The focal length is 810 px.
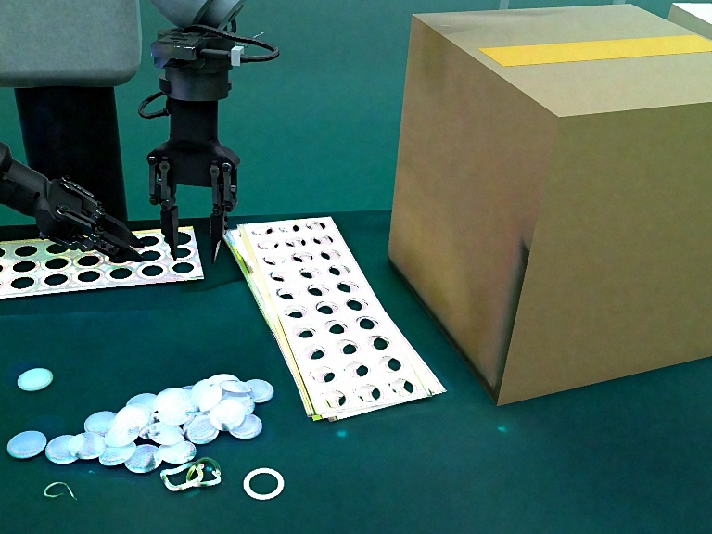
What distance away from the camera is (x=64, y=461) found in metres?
0.686

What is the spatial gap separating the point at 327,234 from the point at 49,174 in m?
0.404

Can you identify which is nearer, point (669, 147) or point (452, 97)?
point (669, 147)

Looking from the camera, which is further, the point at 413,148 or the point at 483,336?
the point at 413,148

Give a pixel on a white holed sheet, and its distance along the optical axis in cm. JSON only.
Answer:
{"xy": [6, 263], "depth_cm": 92.7}

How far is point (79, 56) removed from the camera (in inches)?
39.75

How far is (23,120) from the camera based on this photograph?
1.083 m

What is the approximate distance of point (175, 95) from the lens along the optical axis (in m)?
0.783

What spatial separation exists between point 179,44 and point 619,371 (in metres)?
0.538

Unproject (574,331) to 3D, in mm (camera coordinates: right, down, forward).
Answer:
(207, 61, 765)

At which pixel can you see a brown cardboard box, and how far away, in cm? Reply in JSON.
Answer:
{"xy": [580, 195], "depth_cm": 67.3}

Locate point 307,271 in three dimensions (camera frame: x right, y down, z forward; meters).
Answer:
(-0.058, 0.005, 0.955)

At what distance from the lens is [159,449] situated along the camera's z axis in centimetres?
70.1

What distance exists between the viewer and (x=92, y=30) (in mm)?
996

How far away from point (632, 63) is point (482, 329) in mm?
284

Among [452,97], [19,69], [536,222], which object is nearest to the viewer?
[536,222]

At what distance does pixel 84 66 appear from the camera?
1.018 m

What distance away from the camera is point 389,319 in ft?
2.916

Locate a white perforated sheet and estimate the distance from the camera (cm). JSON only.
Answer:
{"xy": [396, 349], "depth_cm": 83.4}

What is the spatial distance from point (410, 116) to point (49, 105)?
0.495 meters
